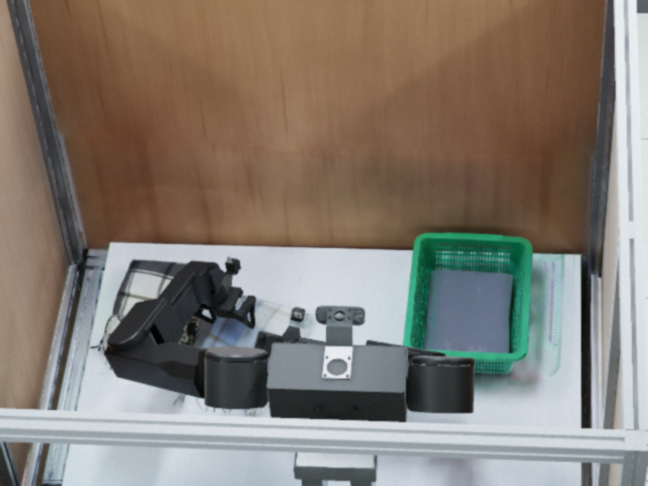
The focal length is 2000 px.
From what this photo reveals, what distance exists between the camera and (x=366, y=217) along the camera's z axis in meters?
4.58

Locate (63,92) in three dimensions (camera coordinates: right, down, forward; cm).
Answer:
(-56.6, -32.6, 434.9)

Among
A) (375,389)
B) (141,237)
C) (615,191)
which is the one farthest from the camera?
(141,237)

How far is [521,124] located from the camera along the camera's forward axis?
431.4cm

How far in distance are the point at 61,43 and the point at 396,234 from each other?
0.91 metres

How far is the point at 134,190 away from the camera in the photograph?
4577mm

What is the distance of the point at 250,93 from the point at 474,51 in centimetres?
49.8

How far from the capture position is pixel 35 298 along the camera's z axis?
443.9 cm

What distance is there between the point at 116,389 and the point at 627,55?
4.637 feet

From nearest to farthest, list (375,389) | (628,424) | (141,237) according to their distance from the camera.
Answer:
(628,424)
(375,389)
(141,237)

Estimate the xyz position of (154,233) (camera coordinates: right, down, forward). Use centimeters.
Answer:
(-39.7, -2.2, 468.7)

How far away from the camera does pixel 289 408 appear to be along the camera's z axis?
3.81 metres

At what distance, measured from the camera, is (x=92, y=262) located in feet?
15.45

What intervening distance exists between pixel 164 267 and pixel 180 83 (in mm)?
493

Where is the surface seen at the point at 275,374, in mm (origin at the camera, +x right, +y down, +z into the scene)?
(-91, 248, 3790)

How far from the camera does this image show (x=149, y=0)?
4.12 m

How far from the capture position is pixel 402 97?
14.045 feet

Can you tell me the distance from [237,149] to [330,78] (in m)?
0.31

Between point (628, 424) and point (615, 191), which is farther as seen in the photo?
point (615, 191)

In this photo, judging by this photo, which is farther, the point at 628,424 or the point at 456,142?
the point at 456,142

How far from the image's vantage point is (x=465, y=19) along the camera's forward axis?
13.435ft

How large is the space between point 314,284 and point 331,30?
70.4 cm

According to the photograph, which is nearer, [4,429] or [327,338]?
[4,429]
